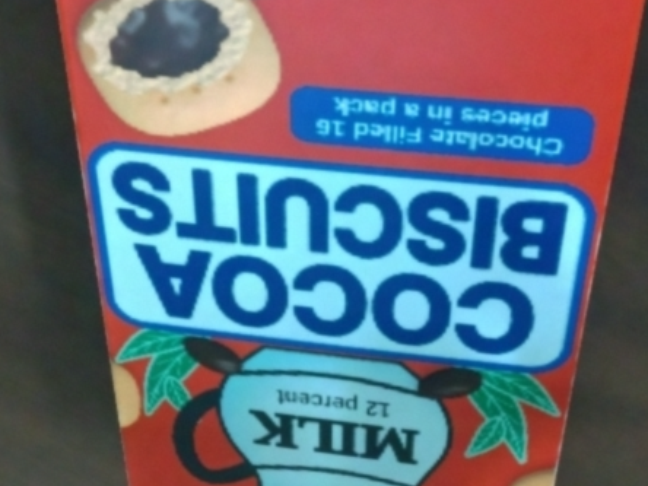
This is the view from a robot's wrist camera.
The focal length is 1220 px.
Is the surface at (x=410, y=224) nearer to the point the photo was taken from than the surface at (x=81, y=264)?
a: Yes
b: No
a
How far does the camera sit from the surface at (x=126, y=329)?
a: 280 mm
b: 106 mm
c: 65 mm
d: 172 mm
d
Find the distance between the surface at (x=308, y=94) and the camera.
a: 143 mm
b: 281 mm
a
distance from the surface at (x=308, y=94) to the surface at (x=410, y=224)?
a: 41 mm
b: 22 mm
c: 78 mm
b
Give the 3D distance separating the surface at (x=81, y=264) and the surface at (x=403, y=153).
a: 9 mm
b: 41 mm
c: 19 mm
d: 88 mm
d
